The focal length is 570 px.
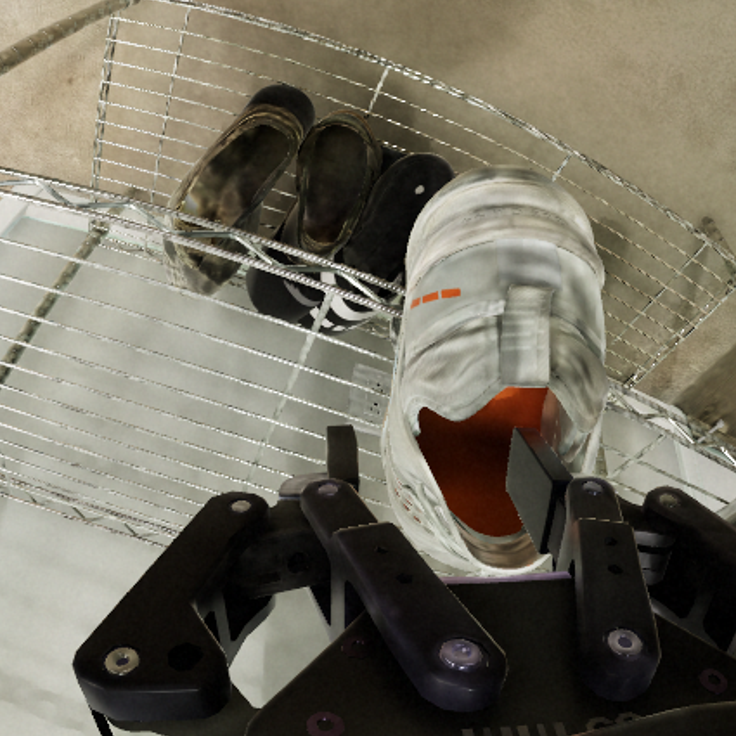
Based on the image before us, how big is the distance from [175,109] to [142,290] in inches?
11.44

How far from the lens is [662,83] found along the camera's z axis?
68.0 centimetres

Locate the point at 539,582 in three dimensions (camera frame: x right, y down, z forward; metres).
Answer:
(0.031, 0.038, 0.095)

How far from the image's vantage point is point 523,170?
0.730 ft

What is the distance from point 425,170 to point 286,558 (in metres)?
0.61

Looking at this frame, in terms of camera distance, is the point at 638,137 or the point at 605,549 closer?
the point at 605,549

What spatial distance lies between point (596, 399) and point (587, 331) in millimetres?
24

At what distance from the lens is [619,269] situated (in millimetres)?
923

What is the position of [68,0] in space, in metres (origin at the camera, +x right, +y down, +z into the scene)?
(-0.423, -0.569, 0.657)

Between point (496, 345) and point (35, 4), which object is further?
point (35, 4)

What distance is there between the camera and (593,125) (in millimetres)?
750

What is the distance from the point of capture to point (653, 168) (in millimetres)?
778

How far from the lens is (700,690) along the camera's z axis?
0.07 m

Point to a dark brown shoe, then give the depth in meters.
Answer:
[262, 148], 0.660 meters

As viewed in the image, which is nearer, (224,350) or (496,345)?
(496,345)

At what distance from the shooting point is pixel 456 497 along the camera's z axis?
0.39 m

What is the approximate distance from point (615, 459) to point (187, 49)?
0.98m

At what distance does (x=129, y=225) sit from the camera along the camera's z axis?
0.27m
